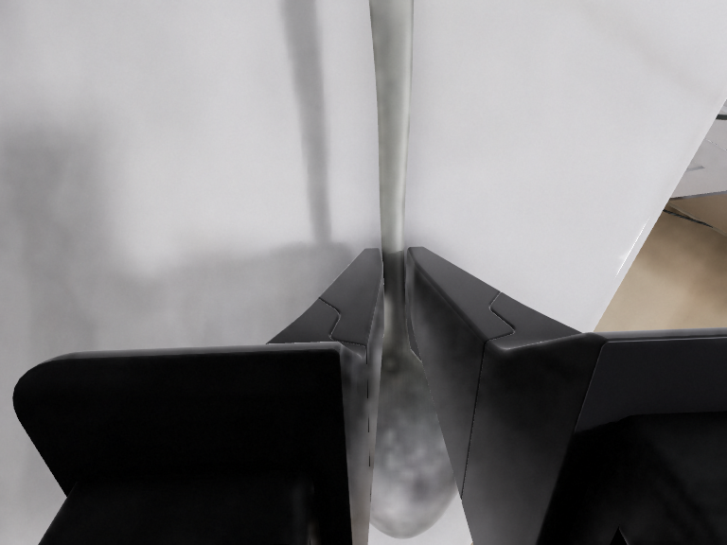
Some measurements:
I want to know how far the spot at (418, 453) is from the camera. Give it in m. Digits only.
0.109
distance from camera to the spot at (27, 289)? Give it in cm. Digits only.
13.3
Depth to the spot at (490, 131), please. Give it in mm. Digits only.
130
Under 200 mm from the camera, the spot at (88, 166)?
Yep.
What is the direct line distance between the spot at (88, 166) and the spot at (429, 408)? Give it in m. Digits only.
0.125
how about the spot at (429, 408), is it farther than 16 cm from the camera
Nope.
